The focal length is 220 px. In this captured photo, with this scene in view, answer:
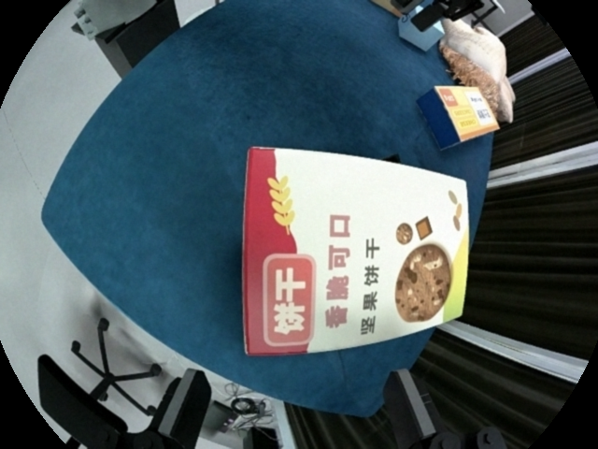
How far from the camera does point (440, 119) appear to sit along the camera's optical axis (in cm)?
26.3

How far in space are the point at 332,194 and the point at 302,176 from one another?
1.6 cm

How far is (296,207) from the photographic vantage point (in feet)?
0.322

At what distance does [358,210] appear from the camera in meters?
0.105

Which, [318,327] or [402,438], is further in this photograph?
[318,327]

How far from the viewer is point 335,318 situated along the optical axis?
10.0 centimetres

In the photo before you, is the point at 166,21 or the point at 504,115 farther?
the point at 504,115

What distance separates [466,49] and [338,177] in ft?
1.743

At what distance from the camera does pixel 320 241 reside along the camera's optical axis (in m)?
0.100

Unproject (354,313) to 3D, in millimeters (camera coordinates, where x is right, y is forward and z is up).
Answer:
(28, 102, -45)

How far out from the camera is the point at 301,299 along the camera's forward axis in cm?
9.7

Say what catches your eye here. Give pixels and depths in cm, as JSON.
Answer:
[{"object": "beige fringed cloth", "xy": [481, 63], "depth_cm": 26.6}, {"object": "cookie box", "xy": [363, 278], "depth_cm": 10.3}]

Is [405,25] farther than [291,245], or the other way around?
[405,25]

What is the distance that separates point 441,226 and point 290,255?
9.5 cm

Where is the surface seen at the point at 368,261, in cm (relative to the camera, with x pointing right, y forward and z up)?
(3.4, 10.5, -1.8)

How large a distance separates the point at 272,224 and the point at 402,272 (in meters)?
0.074

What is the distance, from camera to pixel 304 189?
0.325 feet

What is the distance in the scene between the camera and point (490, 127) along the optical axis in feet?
0.910
